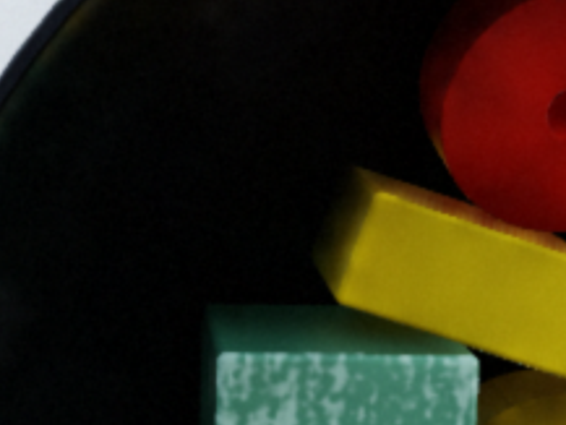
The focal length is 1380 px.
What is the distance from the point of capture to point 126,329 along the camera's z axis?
196mm

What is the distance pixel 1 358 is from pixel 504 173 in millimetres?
71

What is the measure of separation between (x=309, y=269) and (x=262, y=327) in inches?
0.79

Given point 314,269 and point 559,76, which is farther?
point 314,269

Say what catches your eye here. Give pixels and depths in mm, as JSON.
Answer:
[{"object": "yellow block", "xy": [384, 246], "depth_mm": 174}, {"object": "red disc", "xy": [468, 79], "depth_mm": 181}]

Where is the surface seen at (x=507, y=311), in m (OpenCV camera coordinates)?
(0.028, 0.012, 0.177)

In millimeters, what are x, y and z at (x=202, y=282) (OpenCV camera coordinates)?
(-12, 10, 201)

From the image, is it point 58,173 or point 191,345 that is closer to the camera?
point 58,173

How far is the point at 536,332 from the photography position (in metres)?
0.178

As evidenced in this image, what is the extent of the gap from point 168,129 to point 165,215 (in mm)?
15

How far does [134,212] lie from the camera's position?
0.619ft

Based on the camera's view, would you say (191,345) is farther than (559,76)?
Yes

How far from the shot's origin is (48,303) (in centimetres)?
18.0

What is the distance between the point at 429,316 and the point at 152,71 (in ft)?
0.152

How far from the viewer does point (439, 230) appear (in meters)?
0.175

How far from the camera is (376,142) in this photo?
0.661 ft

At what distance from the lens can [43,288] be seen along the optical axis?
0.178 metres

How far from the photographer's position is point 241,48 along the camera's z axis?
0.603ft
